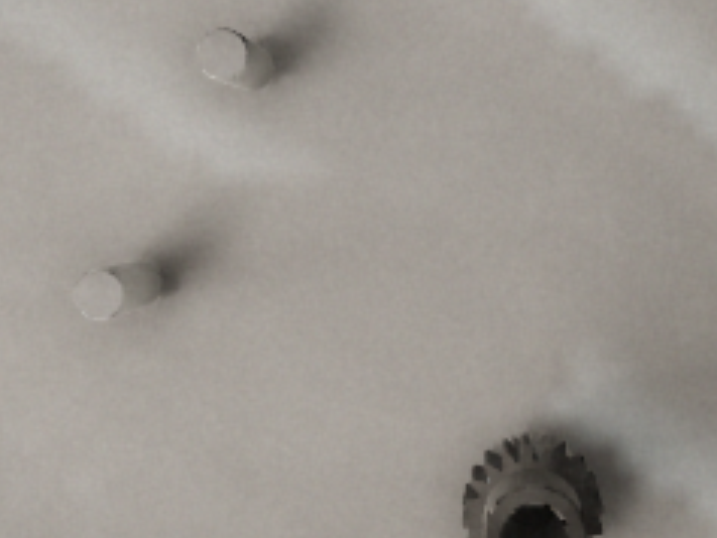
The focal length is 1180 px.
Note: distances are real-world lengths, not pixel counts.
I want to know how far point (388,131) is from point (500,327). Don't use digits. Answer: Four centimetres.
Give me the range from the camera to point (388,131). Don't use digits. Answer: Nineteen centimetres.
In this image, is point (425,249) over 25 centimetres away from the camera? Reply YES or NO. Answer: NO.
